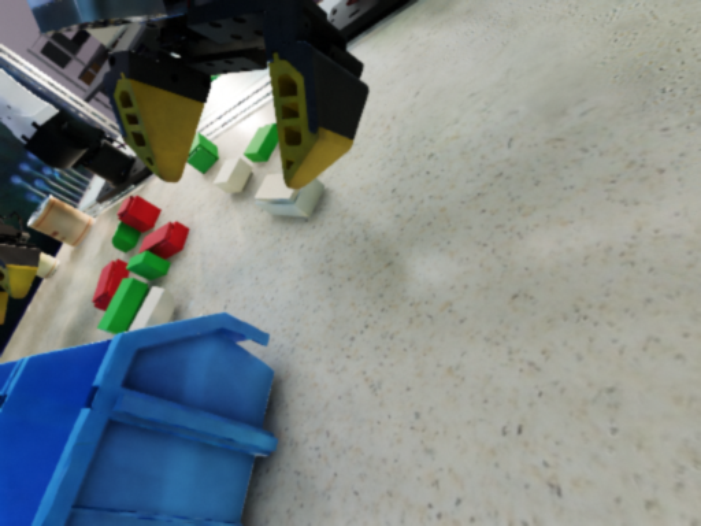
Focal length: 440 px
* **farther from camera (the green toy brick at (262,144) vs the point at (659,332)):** The green toy brick at (262,144).
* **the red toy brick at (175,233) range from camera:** 51 cm.
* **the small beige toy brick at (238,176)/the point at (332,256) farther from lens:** The small beige toy brick at (238,176).
